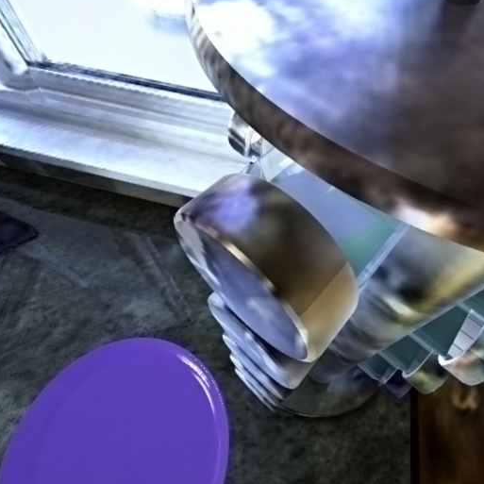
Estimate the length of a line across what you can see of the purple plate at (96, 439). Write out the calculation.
Real size ≈ 18.7 cm
Opposite edges: (4, 457), (228, 457)
Size in the image = 228 − 4 = 224 px
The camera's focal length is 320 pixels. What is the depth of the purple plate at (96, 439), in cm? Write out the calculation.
Distance from the camera = focal length × real size / size in the image = 320 × 18.7 / 224 = 26.7 cm
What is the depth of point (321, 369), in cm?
26.2
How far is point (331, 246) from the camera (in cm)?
6.1
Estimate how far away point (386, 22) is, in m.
0.062
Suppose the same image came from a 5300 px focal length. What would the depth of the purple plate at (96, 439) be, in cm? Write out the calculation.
Distance from the camera = focal length × real size / size in the image = 5300 × 18.7 / 224 = 442.5 cm
